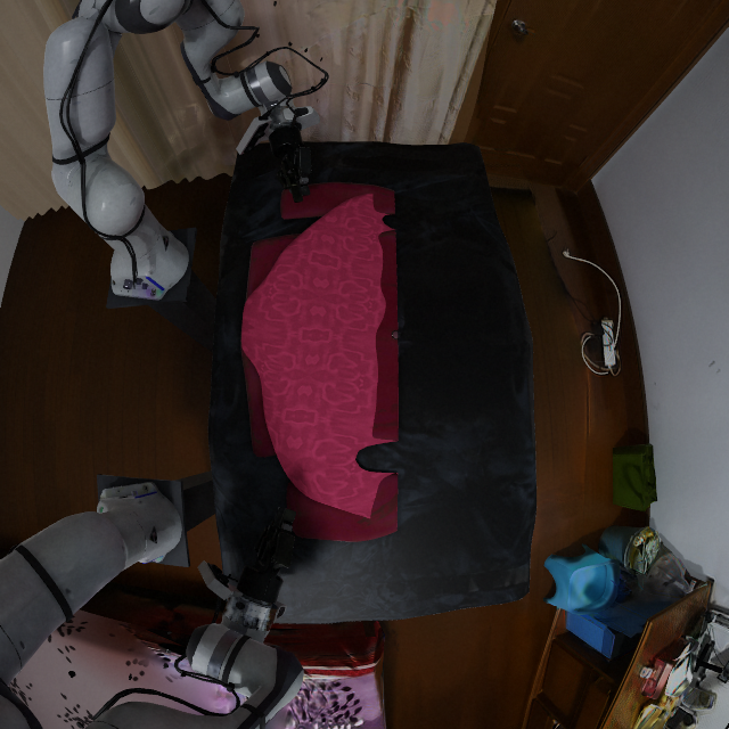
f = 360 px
* **the pink garment span across:** 0.333 m
* **Euclidean the green bag at column 631, row 494–the crumpled wrappers at column 638, row 553:** 0.301 m
* **closest between the pink garment and the crumpled wrappers at column 638, row 553:** the pink garment
